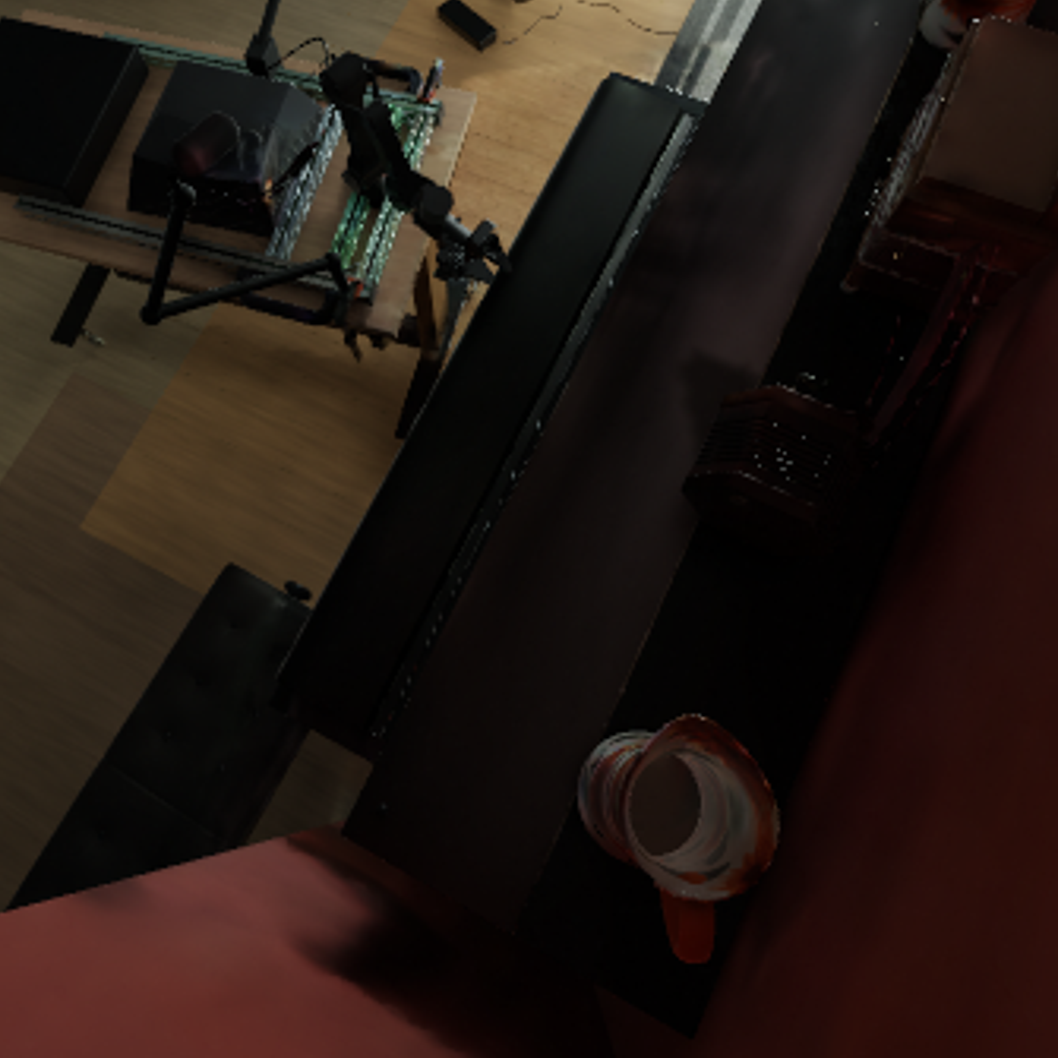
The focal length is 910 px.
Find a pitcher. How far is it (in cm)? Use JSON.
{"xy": [696, 800], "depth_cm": 100.2}
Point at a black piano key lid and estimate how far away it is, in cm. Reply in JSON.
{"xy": [386, 623], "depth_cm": 158.4}
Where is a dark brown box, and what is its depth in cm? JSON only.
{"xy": [1005, 175], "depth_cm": 95.5}
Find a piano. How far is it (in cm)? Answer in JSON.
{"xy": [503, 686], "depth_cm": 106.9}
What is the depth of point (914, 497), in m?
1.089
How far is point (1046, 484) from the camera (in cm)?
73.1
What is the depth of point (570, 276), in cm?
175.7
